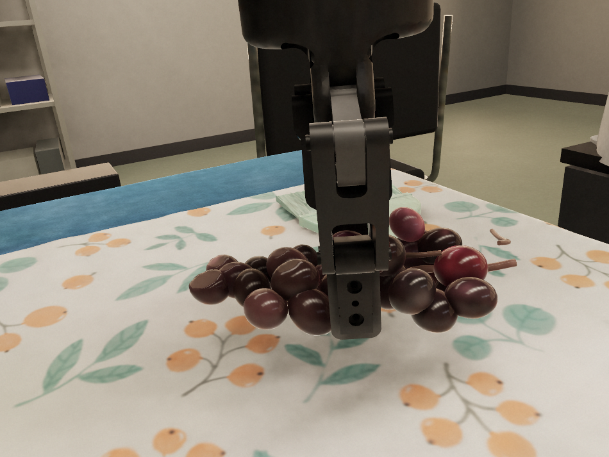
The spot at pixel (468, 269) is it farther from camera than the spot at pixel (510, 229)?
No.
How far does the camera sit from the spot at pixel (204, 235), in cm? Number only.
45.9
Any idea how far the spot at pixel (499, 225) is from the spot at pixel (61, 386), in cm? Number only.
33.9
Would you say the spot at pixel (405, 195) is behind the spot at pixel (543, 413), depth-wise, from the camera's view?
Yes.
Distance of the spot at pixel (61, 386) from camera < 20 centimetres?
No.
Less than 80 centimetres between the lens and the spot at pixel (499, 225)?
Yes.
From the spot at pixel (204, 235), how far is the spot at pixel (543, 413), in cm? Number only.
30.6
